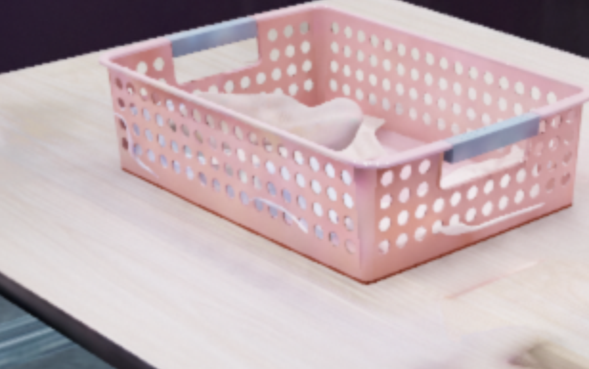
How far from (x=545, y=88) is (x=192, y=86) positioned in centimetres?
26.8

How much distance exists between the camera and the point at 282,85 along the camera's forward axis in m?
1.308

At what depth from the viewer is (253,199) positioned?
1105 millimetres

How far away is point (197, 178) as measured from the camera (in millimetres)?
1150

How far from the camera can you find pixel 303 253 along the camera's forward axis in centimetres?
107.9

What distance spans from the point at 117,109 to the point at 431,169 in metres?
0.269

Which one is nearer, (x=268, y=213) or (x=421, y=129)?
(x=268, y=213)

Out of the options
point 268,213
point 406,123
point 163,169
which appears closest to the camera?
point 268,213

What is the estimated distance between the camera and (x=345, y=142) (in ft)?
3.811

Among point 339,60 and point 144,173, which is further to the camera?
point 339,60

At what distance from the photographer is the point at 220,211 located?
1139 mm

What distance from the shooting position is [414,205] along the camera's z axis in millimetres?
1040

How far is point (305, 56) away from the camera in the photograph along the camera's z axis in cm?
131.6

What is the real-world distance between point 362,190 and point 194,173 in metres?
0.177

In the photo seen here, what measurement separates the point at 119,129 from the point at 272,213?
15.1 centimetres

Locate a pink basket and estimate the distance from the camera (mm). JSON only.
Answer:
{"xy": [423, 167], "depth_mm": 1211}

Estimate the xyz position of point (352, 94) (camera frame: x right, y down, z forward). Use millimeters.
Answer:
(45, -69, 1307)

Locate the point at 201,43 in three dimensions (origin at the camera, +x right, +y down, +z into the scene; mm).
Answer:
(-68, -104, 1254)
